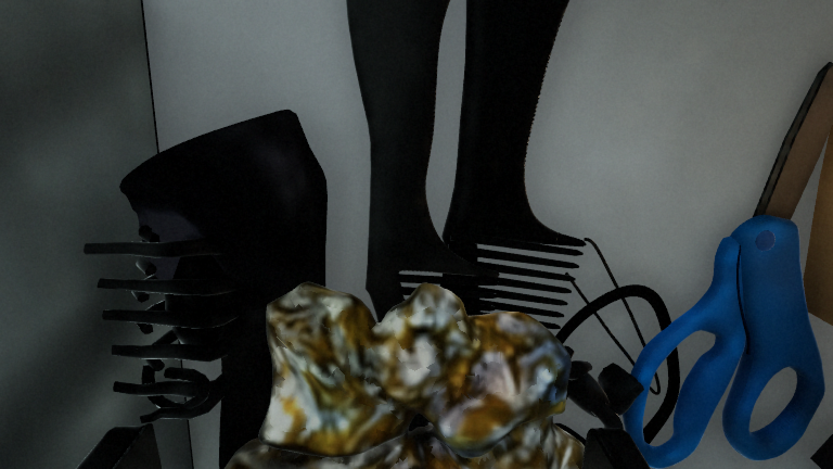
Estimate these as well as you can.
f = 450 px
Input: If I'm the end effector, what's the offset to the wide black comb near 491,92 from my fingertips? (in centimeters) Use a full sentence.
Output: Relative to the jaws and in their own frame, the wide black comb near 491,92 is 3.1 centimetres to the right, 6.7 centimetres up and 5.5 centimetres forward.
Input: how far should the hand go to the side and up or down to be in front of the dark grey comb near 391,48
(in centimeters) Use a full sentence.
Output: The horizontal and vertical correction to target the dark grey comb near 391,48 is 0.2 centimetres to the right and 7.9 centimetres up.
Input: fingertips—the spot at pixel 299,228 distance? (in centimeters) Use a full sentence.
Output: Measured from the fingertips, the spot at pixel 299,228 is 6.3 centimetres away.
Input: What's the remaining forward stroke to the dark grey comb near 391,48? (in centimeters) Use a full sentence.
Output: The axial distance from the jaws to the dark grey comb near 391,48 is 5.9 centimetres.
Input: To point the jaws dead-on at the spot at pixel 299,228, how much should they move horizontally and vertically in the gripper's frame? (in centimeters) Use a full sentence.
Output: The sideways and vertical offset from the gripper's axis to the spot at pixel 299,228 is 2.7 centimetres to the left and 2.7 centimetres up.
